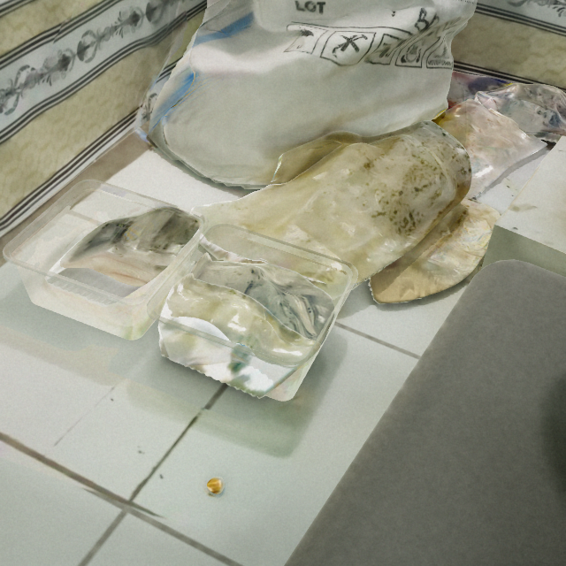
Question: Depth to the surface at (486, 119), please. Measure in centimetres.
Answer: About 122.5 cm

Question: Depth to the clear plastic container at pixel (202, 348), please. Measure in centimetres.
Answer: About 81.3 cm

Question: Depth to the surface at (401, 292), please. Measure in centimetres.
Answer: About 94.9 cm

Question: Depth to the surface at (429, 364), please. Measure in centimetres.
Answer: About 61.6 cm

